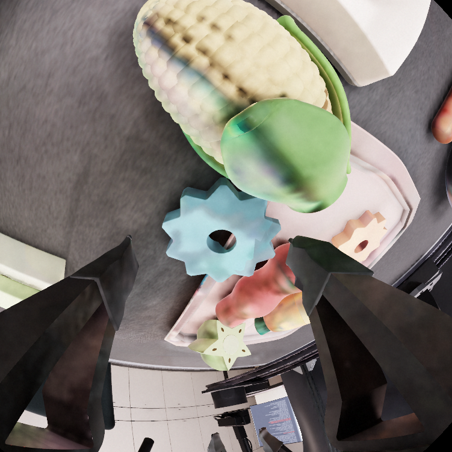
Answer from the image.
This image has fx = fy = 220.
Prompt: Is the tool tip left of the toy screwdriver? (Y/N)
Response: Y

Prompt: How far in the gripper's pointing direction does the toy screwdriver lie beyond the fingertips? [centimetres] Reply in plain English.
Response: Something like 3.5 cm.

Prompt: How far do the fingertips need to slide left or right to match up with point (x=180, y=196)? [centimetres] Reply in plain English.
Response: Looks like 1.4 cm left.

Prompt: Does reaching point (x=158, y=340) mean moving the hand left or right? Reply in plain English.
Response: Left, that's it.

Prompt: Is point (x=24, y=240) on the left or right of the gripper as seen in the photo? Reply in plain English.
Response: The answer is left.

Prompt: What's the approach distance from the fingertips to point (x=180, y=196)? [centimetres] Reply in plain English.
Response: 2.2 cm in the pointing direction.

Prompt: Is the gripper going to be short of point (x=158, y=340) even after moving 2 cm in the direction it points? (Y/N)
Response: Y

